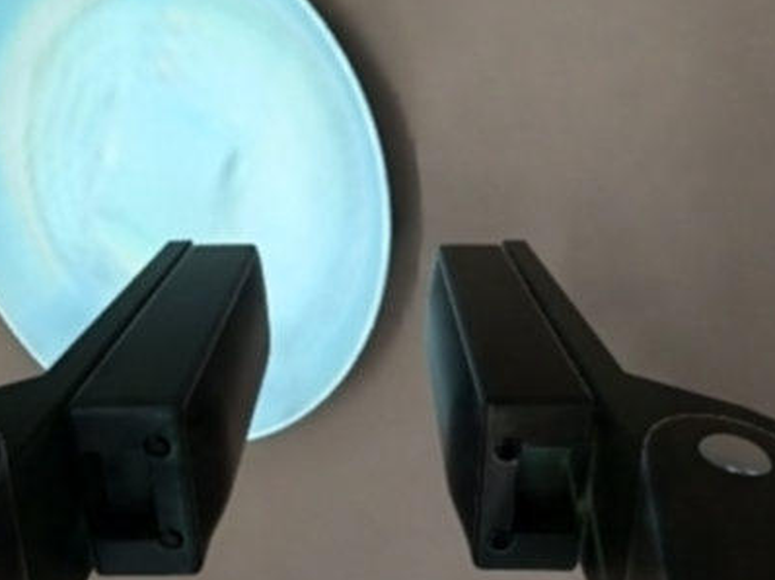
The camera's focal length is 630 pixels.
- Image-frame vertical shift to point the jaws at the point at (369, 392): down
- tool tip to the point at (369, 392) along axis: 100 mm
- the point at (369, 392) lateral offset from the fingertips: right 4 mm
